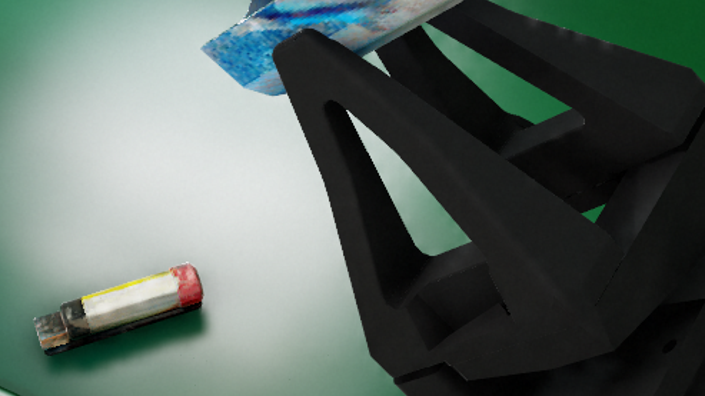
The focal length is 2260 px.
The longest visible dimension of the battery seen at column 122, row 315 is 6.8 centimeters.
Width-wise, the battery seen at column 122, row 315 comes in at 1.9 centimeters.
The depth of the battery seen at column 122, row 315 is 89.6 centimeters.
